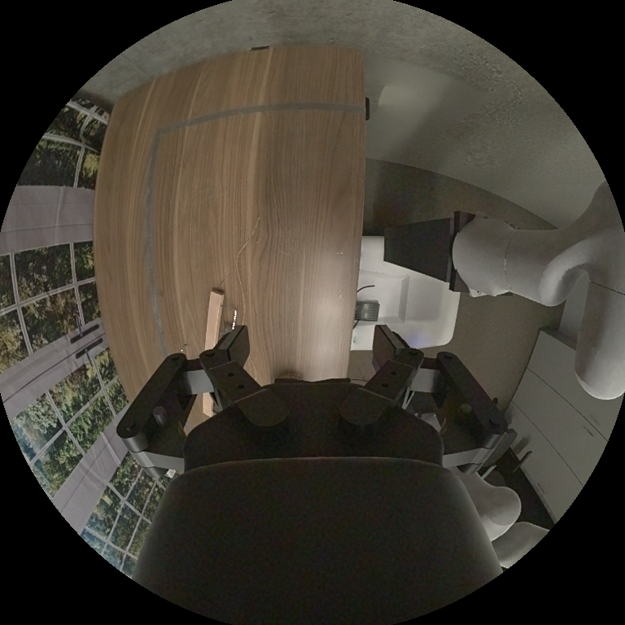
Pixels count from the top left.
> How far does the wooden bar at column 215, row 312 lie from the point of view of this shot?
42.6 centimeters, roughly.
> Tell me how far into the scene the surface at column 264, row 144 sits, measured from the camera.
About 33.9 centimeters.
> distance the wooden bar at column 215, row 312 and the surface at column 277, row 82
Approximately 52.2 centimeters.
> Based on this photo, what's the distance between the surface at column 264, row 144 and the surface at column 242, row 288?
Around 29.6 centimeters.
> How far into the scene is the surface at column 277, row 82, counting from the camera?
About 28.6 centimeters.
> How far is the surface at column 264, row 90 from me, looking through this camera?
The surface at column 264, row 90 sits about 29.4 centimeters away.
